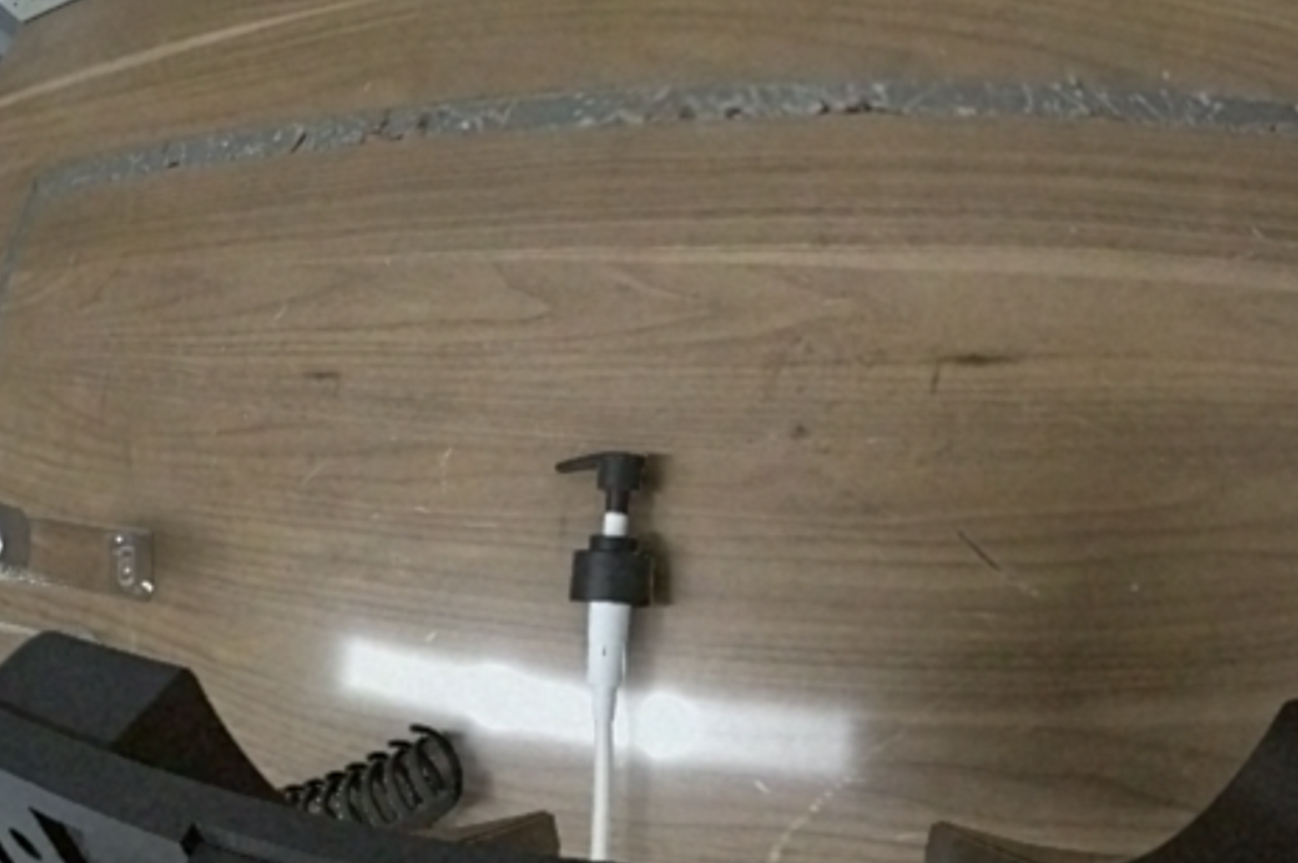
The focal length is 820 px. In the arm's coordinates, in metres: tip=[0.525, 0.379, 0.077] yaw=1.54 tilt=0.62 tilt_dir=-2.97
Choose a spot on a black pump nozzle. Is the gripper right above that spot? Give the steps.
Black pump nozzle: at (618, 578)
Where the gripper would land: (804, 737)
Error right in the image ~ -0.062 m
Error up in the image ~ 0.056 m
Image right, in the arm's axes = (cos(yaw), sin(yaw)) = (cos(1.54), sin(1.54)) = (0.031, 1.000)
Image up, in the arm's axes = (-sin(yaw), cos(yaw)) = (-1.000, 0.031)
Move = error right * image right + error up * image up = -0.062 * (0.031, 1.000) + 0.056 * (-1.000, 0.031) = (-0.058, -0.060) m
Goal = tip + move = (0.525, 0.379) + (-0.058, -0.060) = (0.467, 0.319) m
Distance to move = sqrt((-0.058)**2 + (-0.060)**2) = 0.083 m
Lined up (within 0.02 m)? 0.083 >= 0.02, so no
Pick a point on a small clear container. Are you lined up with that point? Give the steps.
Small clear container: at (82, 542)
Where the gripper would land: (804, 737)
Error right in the image ~ -0.330 m
Error up in the image ~ 0.045 m
Image right, in the arm's axes = (cos(yaw), sin(yaw)) = (cos(1.54), sin(1.54)) = (0.031, 1.000)
Image up, in the arm's axes = (-sin(yaw), cos(yaw)) = (-1.000, 0.031)
Move = error right * image right + error up * image up = -0.330 * (0.031, 1.000) + 0.045 * (-1.000, 0.031) = (-0.055, -0.329) m
Goal = tip + move = (0.525, 0.379) + (-0.055, -0.329) = (0.470, 0.050) m
Distance to move = sqrt((-0.055)**2 + (-0.329)**2) = 0.334 m
Lined up (within 0.02 m)? 0.334 >= 0.02, so no
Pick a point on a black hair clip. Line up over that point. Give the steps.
Black hair clip: at (433, 797)
Where the gripper would land: (804, 737)
Error right in the image ~ -0.134 m
Error up in the image ~ -0.032 m
Image right, in the arm's axes = (cos(yaw), sin(yaw)) = (cos(1.54), sin(1.54)) = (0.031, 1.000)
Image up, in the arm's axes = (-sin(yaw), cos(yaw)) = (-1.000, 0.031)
Move = error right * image right + error up * image up = -0.134 * (0.031, 1.000) + (-0.032) * (-1.000, 0.031) = (0.028, -0.135) m
Goal = tip + move = (0.525, 0.379) + (0.028, -0.135) = (0.553, 0.244) m
Distance to move = sqrt(0.028**2 + (-0.135)**2) = 0.138 m
Lined up already (within 0.02 m)? 0.138 >= 0.02, so no
